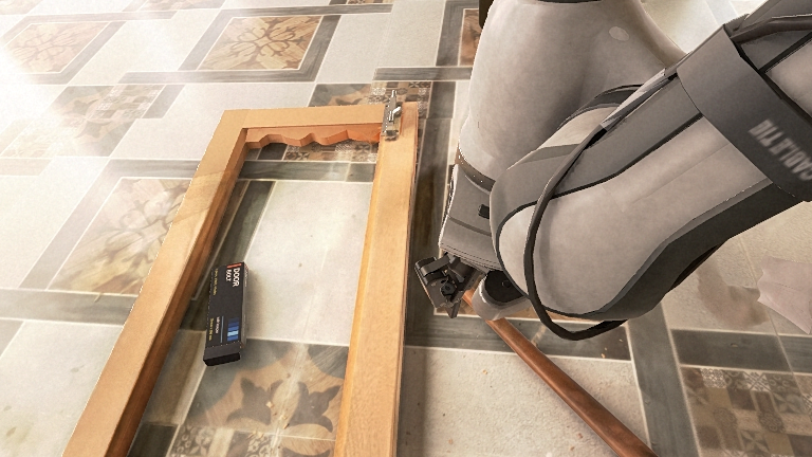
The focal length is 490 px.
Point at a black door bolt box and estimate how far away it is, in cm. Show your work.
Position in the image: (223, 308)
Opposite edges: (208, 311), (247, 315)
Span in the image = sqrt((247 - 208)^2 + (315 - 311)^2) = 39 px
Real span ≈ 5.3 cm
Depth = focal length * real span / span in the image = 490 * 5.3 / 39 = 66.6 cm
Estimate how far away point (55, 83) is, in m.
1.150
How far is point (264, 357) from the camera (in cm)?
64.7
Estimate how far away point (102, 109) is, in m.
1.060
